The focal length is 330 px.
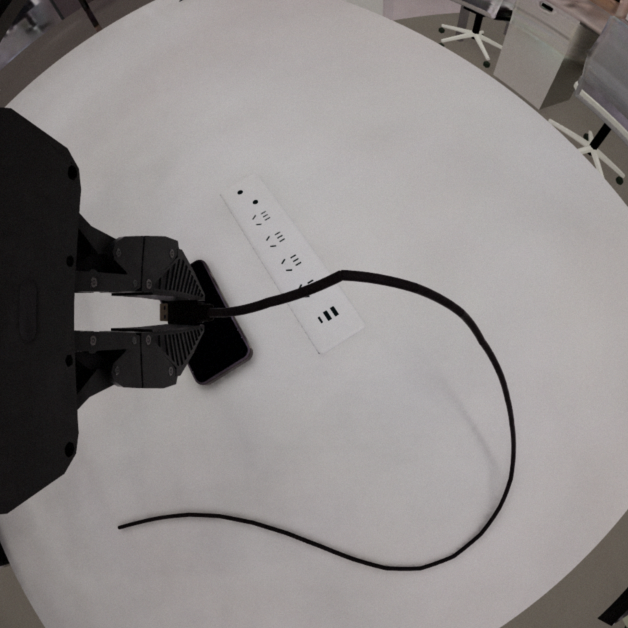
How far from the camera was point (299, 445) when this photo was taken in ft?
1.125

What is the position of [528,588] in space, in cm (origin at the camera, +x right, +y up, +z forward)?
(28.1, -35.4, 25.0)

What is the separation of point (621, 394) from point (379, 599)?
0.428 meters

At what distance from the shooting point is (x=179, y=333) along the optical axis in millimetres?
165

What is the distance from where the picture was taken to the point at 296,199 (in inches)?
17.28

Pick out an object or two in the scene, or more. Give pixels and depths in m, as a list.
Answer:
- white usb socket panel [296, 262]: 0.405 m
- black usb plug [191, 311]: 0.187 m
- black usb cable [230, 312]: 0.175 m

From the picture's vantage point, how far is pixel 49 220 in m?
0.055

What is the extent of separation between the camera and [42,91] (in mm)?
775

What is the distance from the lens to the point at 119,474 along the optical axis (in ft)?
1.133

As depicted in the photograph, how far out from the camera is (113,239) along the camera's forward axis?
0.106 m

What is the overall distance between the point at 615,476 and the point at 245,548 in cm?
50.8

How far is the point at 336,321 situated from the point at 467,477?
0.240 meters

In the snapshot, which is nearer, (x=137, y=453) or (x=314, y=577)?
(x=314, y=577)

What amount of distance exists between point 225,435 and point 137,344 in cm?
26.7

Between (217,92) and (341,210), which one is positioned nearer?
(341,210)

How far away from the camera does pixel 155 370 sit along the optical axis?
0.136 m

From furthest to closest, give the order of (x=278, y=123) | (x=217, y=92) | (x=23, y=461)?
(x=217, y=92) → (x=278, y=123) → (x=23, y=461)

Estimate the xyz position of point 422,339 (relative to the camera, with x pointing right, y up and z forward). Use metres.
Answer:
(0.127, -0.030, 0.365)
